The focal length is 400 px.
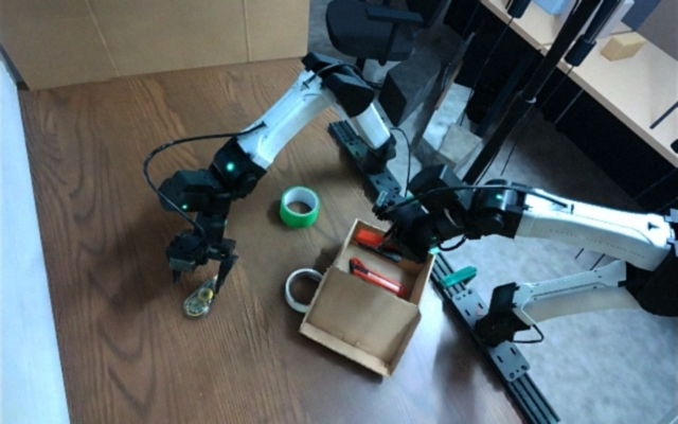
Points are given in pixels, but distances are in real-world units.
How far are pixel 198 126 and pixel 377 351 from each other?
74.9 centimetres

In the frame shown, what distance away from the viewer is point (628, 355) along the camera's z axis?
1.795 meters

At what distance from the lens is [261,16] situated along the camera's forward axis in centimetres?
119.2

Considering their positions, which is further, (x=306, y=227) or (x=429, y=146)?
(x=429, y=146)

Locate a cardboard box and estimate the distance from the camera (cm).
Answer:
[381,321], 79.3 cm

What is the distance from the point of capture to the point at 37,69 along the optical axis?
1012 millimetres

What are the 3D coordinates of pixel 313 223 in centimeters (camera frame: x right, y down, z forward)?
(-6.4, 2.7, 97.4)

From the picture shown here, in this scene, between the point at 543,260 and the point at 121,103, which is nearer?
the point at 121,103

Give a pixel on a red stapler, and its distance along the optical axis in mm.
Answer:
(366, 236), 788 mm

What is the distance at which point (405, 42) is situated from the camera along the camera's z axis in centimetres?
207.7

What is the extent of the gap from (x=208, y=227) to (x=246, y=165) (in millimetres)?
140

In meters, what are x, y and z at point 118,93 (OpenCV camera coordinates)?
(-0.612, -0.327, 1.099)

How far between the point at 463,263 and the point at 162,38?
1.543 meters

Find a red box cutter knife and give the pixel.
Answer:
(398,289)

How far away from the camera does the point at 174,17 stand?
1.089 m

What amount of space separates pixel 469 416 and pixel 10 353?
0.765 m

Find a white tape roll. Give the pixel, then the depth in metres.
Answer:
[318,277], 0.870 metres

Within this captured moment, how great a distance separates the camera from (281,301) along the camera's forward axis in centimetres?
84.0

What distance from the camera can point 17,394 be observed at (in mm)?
500

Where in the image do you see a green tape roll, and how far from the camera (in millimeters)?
(301, 192), 977 millimeters

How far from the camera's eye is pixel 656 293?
54.4 cm

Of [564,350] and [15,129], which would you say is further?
[564,350]
